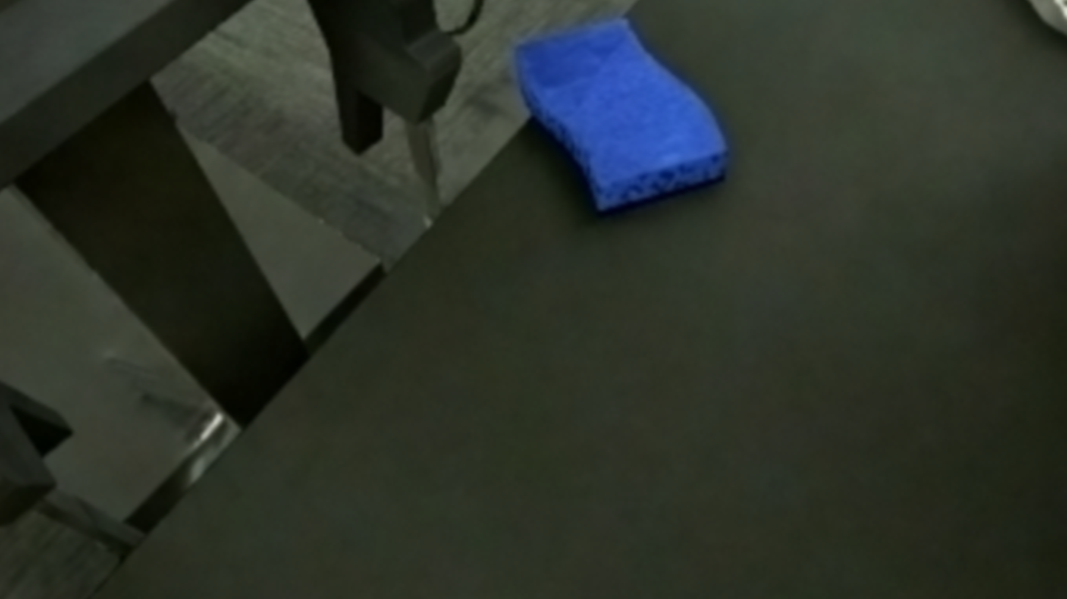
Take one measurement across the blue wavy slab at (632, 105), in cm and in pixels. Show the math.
Actual size ≈ 6.6 cm
Edges: (564, 150), (674, 78)
Apparent size = √((674 - 564)² + (150 - 78)²) = 131 px
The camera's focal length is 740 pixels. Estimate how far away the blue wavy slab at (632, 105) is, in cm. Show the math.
Depth = focal length · actual size / apparent size = 740 · 6.6 / 131 = 37.3 cm
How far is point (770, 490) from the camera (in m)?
0.270
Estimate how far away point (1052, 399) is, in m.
0.280
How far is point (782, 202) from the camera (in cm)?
34.5
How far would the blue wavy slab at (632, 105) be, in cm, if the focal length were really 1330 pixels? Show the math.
Depth = focal length · actual size / apparent size = 1330 · 6.6 / 131 = 67.0 cm
